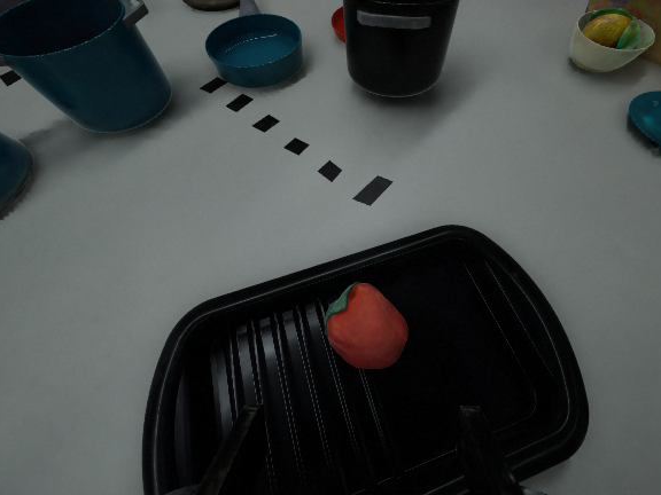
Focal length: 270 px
(1) How far ahead of the fingertips is the red toy fruit at (x=354, y=315), measured along the gripper's pointing direction?
Solution: 5.2 cm or so.
(2) Is the cream bowl at (x=603, y=57) within a radius of 80 cm around the gripper fingertips? (Y/N)
Solution: Y.
(3) How far ahead, along the approach direction, is the teal shallow pan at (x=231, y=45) from the gripper fingers?
Solution: Roughly 31.8 cm.
(4) Are the gripper fingertips closer than 10 cm to point (x=222, y=156)? (Y/N)
Solution: N.
(5) How much should the hand move in the plane at right angles to the fingers to point right at the teal shallow pan?
Solution: Shift it 17.3 cm left and 26.0 cm up.
(6) Determine the left-right offset of the red toy fruit at (x=354, y=315) from the fingertips.
Solution: 0.5 cm left or so.
